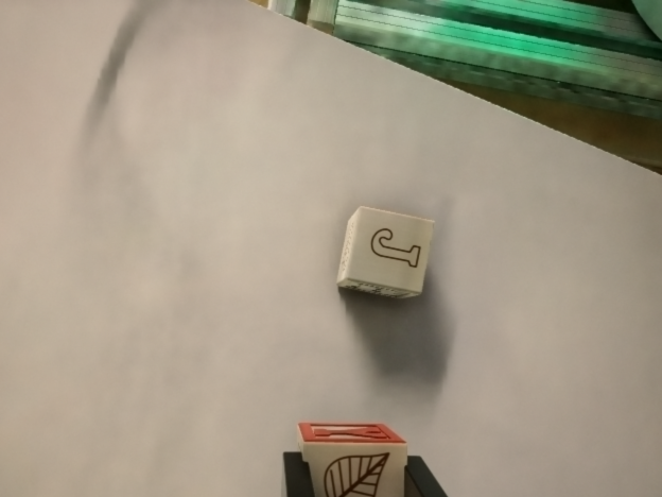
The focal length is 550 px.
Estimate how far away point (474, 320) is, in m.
0.24
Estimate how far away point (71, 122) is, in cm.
24.4
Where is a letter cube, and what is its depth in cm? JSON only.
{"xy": [393, 269], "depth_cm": 21.4}
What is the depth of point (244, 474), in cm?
24.0
